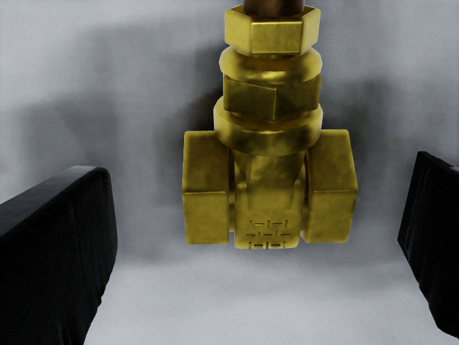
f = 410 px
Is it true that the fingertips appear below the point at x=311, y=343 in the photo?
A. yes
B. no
B

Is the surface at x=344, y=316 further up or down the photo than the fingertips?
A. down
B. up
A

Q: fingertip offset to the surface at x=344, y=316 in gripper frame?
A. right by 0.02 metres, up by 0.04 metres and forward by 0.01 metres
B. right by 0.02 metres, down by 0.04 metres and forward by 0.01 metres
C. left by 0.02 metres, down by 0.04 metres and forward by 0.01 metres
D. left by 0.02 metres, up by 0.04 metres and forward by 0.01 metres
B

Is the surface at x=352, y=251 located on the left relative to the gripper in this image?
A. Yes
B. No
B

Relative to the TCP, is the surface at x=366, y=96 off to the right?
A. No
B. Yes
B

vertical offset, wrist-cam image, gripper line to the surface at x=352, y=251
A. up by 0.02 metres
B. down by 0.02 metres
B

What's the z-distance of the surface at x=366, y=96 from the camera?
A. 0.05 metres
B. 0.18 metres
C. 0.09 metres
C

